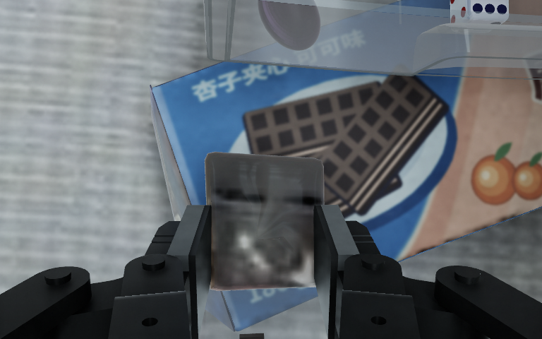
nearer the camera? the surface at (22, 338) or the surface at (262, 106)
The surface at (22, 338).
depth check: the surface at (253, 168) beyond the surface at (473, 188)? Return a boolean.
False
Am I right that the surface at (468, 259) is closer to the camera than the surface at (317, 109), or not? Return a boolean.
False
